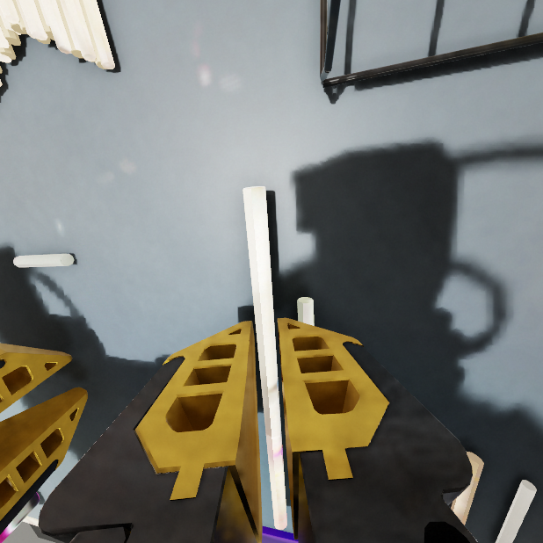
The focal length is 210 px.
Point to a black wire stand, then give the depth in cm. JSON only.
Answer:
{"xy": [325, 70], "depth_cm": 5.8}

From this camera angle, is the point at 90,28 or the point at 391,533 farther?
the point at 90,28

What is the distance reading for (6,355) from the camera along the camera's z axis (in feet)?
0.331

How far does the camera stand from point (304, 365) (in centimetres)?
6.1

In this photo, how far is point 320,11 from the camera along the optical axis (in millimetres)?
66

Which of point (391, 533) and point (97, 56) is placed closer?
point (391, 533)

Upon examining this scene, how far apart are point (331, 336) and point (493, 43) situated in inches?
4.00

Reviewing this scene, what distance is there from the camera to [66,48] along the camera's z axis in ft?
0.256

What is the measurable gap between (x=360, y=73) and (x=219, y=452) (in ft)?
0.357

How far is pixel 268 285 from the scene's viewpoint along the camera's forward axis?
0.087 m

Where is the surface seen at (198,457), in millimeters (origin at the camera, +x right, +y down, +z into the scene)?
(-12, 30, 33)

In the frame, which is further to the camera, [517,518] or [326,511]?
[517,518]

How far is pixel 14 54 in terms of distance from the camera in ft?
0.284

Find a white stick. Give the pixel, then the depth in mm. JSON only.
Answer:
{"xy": [32, 260], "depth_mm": 112}

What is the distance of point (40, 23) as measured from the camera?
0.077 meters

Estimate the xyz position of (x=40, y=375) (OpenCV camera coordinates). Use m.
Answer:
(-0.128, 0.057, 0.114)

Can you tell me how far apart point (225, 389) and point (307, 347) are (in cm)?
3.6

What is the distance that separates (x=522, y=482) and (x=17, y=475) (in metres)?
0.254

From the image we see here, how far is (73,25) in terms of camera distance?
0.074 metres

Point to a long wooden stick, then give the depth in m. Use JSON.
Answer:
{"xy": [260, 229], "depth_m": 0.079}
